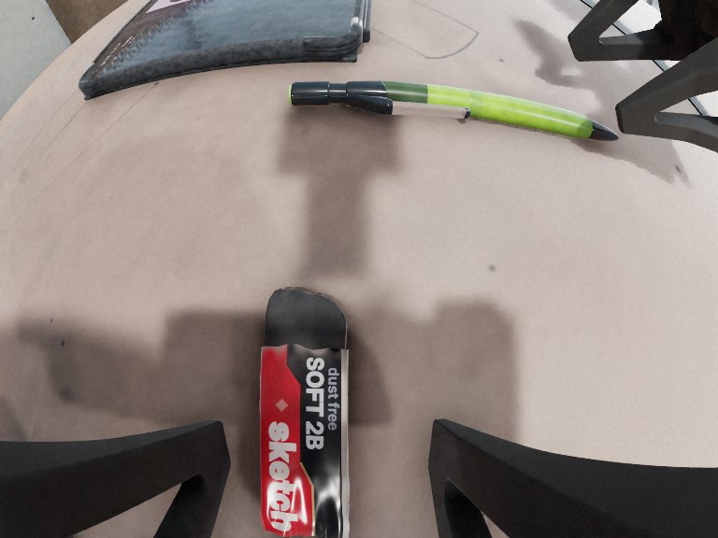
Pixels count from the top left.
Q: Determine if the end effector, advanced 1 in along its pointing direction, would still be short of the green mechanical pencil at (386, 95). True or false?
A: True.
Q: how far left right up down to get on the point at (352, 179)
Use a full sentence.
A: In the wrist camera view, aligning the jaws with the point at (352, 179) takes a move of 0.2 in to the right and 2.6 in up.
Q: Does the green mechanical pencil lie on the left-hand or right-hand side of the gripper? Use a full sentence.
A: Horizontally, the green mechanical pencil is offset from the gripper to the right.
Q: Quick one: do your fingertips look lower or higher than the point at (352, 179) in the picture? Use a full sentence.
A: The fingertips are lower in the picture.
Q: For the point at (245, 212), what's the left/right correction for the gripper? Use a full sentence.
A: Lining my fingers up with the point at (245, 212) takes a sideways move of 1.1 in to the left.
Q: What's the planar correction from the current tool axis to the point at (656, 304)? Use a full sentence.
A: To center the point at (656, 304) on the tool axis, the gripper moves 5.0 in to the right and 1.0 in up.
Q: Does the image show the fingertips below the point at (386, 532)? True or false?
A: False.
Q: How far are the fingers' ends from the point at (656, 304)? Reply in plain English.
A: Straight-line range from the fingertips to the point at (656, 304): 5.2 in.
